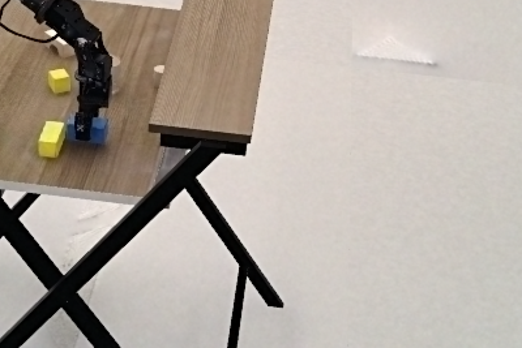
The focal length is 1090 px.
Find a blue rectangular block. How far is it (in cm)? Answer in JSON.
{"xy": [97, 129], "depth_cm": 170.4}
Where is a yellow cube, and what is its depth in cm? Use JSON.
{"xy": [58, 84], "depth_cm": 185.3}
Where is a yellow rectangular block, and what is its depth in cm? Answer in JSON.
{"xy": [52, 130], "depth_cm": 170.8}
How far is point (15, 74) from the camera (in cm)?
190.8
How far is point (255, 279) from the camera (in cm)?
246.3
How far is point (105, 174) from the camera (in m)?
1.665
